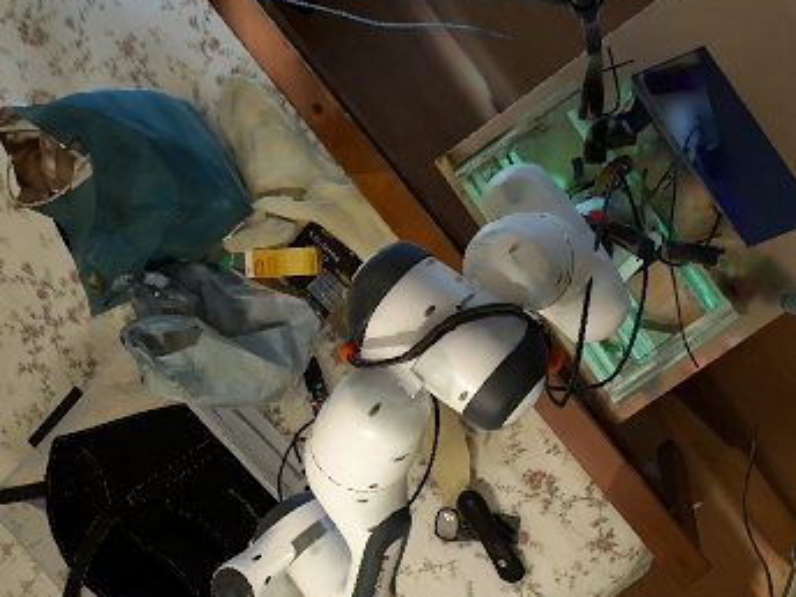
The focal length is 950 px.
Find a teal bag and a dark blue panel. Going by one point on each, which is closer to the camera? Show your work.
Teal bag: pixel (188, 188), depth ≈ 150.8 cm
Dark blue panel: pixel (764, 190), depth ≈ 135.7 cm
Comparison: 135.7 < 150.8
Closer to the camera: dark blue panel
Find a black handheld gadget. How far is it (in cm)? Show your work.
Location: (475, 503)
Edge pixels: (462, 490), (518, 580)
Size in the image = √((518 - 462)² + (580 - 490)²) = 106 px
Actual size ≈ 19.1 cm
Depth = focal length · actual size / size in the image = 950 · 19.1 / 106 = 171.2 cm
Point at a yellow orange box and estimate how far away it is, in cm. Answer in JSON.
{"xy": [290, 267], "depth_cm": 165.5}
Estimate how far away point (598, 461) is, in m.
1.549
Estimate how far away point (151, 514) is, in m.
1.541
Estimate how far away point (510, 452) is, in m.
1.680
